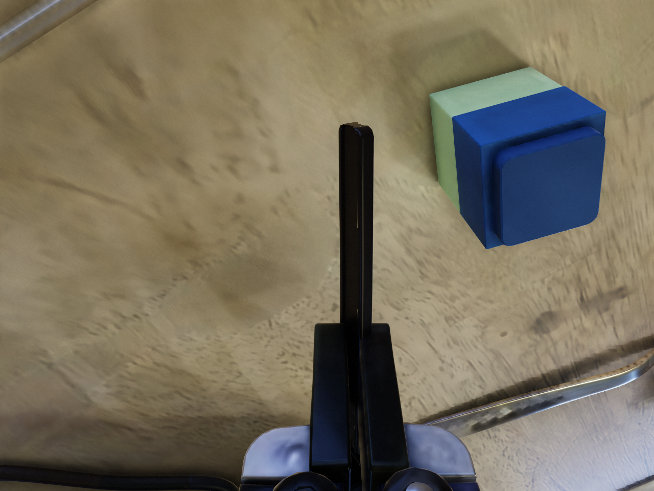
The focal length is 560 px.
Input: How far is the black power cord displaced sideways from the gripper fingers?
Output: 117 millimeters left
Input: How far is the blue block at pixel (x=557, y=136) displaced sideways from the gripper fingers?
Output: 50 millimeters right
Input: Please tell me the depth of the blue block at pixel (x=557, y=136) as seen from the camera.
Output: 135 millimeters
